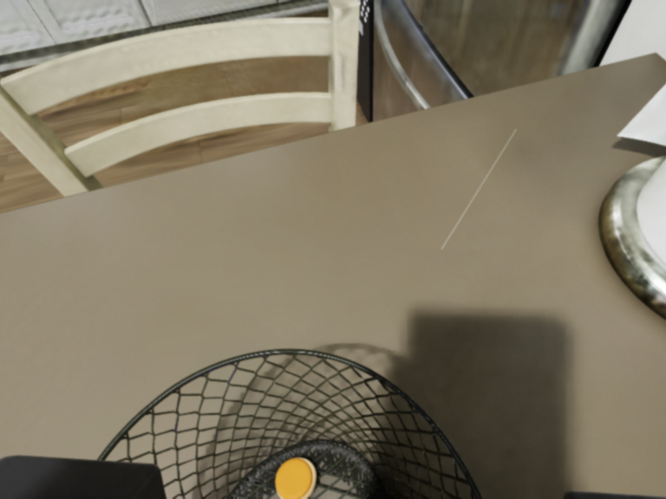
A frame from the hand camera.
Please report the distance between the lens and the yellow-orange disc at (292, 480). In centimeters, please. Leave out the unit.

25.8

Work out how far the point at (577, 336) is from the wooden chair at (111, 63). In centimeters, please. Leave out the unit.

57.3

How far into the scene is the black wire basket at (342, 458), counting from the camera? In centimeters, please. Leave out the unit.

26.8

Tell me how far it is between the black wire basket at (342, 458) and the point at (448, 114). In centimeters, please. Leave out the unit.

34.4

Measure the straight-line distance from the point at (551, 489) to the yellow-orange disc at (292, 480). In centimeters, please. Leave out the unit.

15.8

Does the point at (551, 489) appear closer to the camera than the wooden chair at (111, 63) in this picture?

Yes.

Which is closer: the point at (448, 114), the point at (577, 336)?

point at (577, 336)

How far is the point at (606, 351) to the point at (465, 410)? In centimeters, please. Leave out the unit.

11.3

